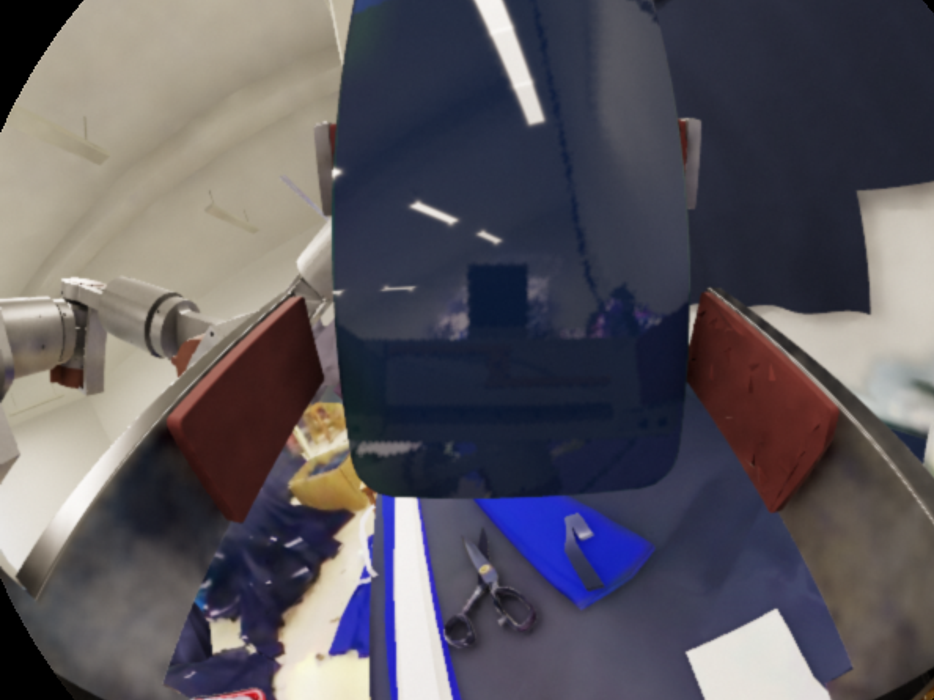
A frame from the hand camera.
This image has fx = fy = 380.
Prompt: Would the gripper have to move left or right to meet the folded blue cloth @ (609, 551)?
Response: Right.

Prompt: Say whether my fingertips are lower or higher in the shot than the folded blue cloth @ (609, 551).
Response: In the shot, the fingertips appear higher than the folded blue cloth @ (609, 551).

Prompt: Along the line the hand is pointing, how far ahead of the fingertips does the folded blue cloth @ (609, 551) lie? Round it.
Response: The folded blue cloth @ (609, 551): 17 centimetres.

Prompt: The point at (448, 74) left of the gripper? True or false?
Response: True.

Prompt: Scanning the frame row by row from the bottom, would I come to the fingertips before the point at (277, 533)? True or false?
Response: False.

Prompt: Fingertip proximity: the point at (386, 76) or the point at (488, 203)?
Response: Go with the point at (488, 203).

